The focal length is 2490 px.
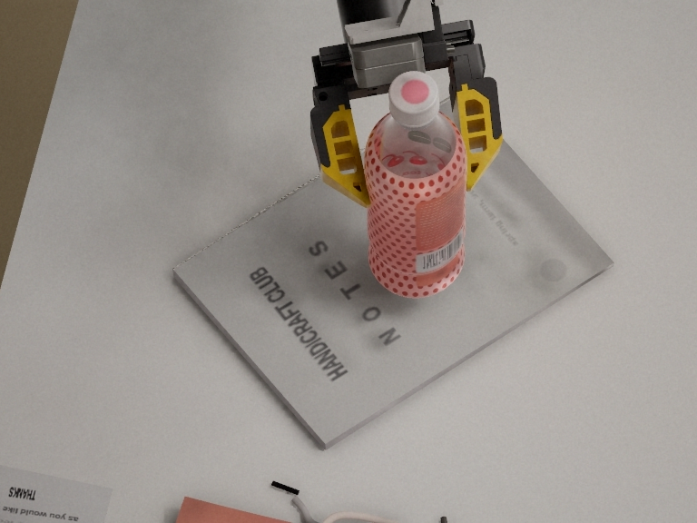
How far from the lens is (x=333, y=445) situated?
162.7 cm

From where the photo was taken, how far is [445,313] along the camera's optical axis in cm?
166.7

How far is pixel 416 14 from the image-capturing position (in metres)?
1.479

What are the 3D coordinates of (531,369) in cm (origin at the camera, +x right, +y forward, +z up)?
(12.1, 165.4, -7.1)

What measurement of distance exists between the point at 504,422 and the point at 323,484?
0.126 meters

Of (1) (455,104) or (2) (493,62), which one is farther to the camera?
(2) (493,62)

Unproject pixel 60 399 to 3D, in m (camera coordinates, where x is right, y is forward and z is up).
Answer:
(-0.191, 1.648, -0.092)

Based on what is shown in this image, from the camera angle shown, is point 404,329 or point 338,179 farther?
point 404,329

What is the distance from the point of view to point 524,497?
160.7 centimetres

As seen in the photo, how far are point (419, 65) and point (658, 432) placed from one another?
0.317 m

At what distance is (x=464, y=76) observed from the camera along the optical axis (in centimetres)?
153.8

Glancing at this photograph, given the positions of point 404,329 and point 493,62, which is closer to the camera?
point 404,329

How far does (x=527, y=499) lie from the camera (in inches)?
63.24

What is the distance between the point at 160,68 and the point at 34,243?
0.544 feet

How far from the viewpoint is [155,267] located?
1.698 metres

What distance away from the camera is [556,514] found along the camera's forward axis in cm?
160.1

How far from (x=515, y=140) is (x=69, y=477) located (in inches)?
15.54

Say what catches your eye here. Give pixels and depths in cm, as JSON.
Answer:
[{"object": "pink drink bottle", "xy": [407, 206], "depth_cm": 152.2}]
